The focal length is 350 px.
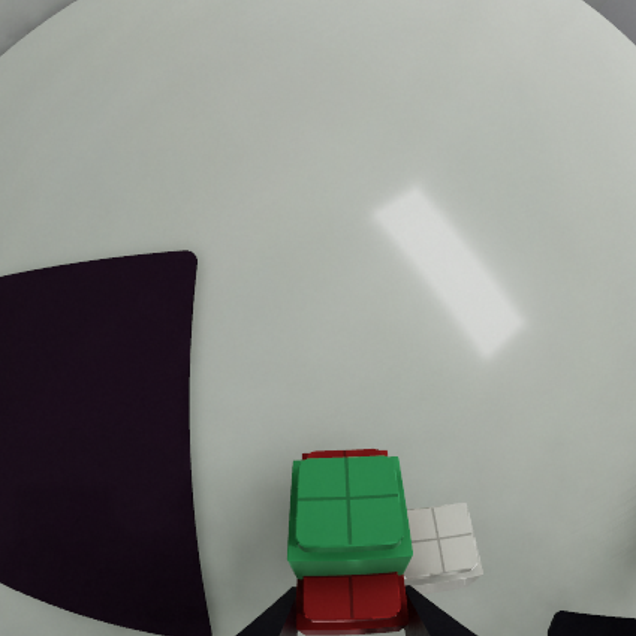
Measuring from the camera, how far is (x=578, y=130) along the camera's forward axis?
0.774 feet

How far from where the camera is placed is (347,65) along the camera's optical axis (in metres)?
0.231

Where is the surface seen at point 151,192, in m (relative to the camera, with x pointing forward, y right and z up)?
(0.202, -0.110, 0.085)

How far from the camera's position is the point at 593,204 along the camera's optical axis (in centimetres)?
21.8

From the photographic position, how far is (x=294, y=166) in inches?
8.19

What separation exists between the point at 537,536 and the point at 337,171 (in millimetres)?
280

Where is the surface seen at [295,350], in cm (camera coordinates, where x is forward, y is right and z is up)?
(18.6, -1.2, -1.8)

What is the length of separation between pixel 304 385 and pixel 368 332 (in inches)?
1.79

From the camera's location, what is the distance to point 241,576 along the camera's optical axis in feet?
0.521

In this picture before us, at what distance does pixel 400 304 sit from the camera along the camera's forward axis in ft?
0.633

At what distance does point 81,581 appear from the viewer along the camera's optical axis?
0.147m

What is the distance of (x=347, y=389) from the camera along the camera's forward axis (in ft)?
0.600

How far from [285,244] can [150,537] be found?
0.192 m

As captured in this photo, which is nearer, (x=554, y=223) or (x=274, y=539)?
(x=274, y=539)

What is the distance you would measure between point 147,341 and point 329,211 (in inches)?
5.13

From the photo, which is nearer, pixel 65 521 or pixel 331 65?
pixel 65 521

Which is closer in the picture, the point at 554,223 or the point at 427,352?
the point at 427,352
